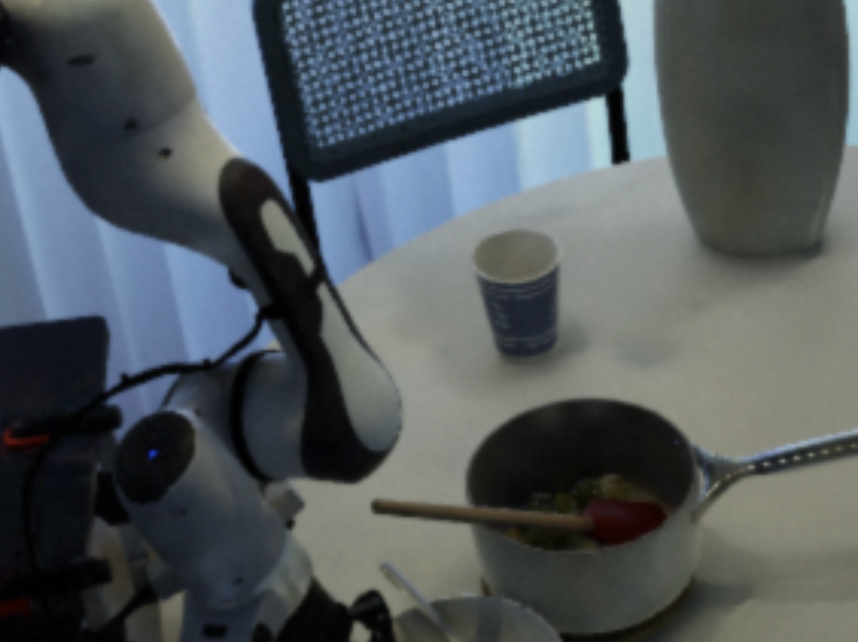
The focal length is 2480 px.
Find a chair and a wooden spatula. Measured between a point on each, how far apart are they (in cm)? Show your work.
Chair: pixel (613, 50), depth ≈ 310.4 cm
Wooden spatula: pixel (637, 521), depth ≈ 216.9 cm
Gap across the image ≈ 48.6 cm
Depth gap = 310.4 − 216.9 = 93.5 cm
Total distance = √(gap across the image² + depth gap²) = √(48.6² + 93.5²) = 105.4 cm
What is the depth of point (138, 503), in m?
1.76
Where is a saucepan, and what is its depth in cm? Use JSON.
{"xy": [561, 445], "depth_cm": 221.6}
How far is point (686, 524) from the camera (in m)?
2.08
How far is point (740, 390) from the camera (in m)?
2.37
